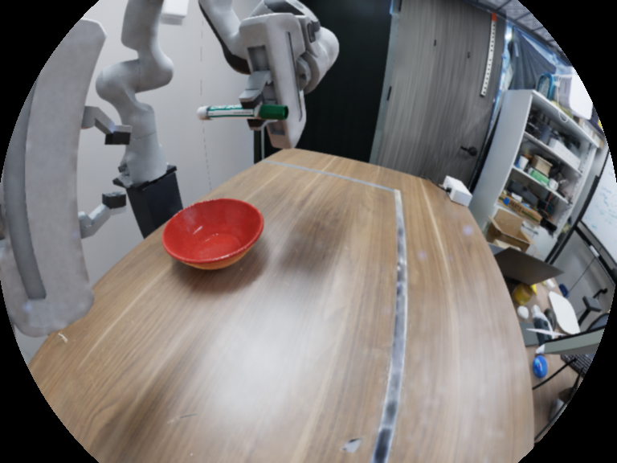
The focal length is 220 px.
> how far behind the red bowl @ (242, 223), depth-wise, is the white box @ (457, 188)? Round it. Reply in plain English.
Something like 22 cm.
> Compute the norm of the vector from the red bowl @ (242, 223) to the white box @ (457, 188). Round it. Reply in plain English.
Somewhere around 66 cm.
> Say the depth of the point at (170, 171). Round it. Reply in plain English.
About 60 cm from the camera.
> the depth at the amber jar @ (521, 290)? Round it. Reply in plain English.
It's 44 cm away.
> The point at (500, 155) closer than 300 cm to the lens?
Yes
